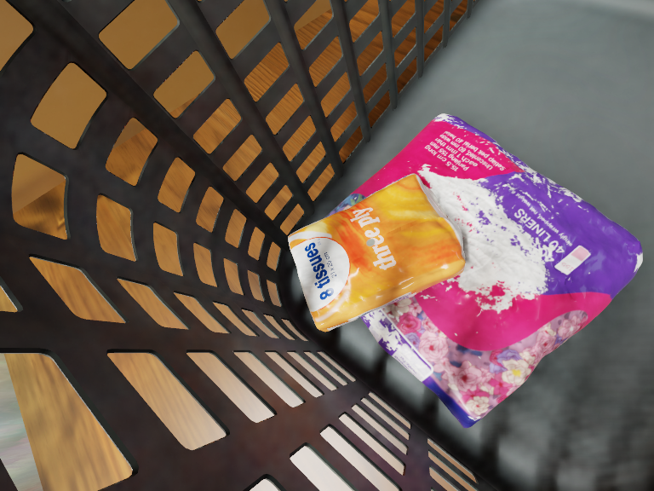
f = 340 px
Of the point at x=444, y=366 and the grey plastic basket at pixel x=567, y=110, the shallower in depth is the point at x=444, y=366.
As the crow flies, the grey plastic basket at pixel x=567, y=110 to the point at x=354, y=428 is 10.7 inches.
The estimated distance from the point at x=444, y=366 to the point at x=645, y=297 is 5.5 inches.
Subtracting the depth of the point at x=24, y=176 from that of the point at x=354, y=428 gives -4.7 inches.
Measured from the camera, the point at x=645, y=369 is 7.2 inches away.
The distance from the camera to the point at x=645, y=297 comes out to 7.6 inches.
